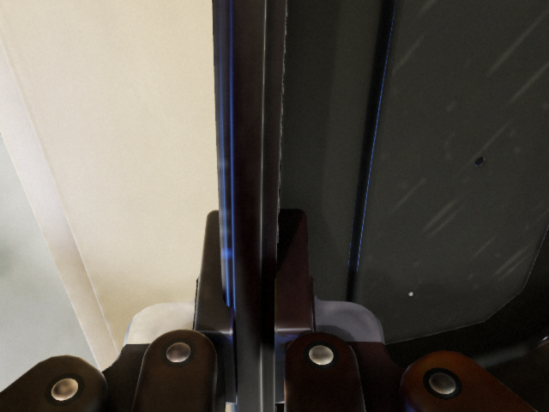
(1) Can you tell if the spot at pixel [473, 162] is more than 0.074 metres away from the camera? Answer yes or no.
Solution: Yes
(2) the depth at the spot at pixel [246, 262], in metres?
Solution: Roughly 0.101 metres
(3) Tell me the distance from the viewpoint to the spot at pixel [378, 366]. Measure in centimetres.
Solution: Roughly 9.9 centimetres
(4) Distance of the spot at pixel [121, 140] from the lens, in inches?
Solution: Roughly 8.8 inches
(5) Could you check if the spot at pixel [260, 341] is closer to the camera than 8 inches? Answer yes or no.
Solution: Yes
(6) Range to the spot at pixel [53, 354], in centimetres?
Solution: Roughly 51.6 centimetres
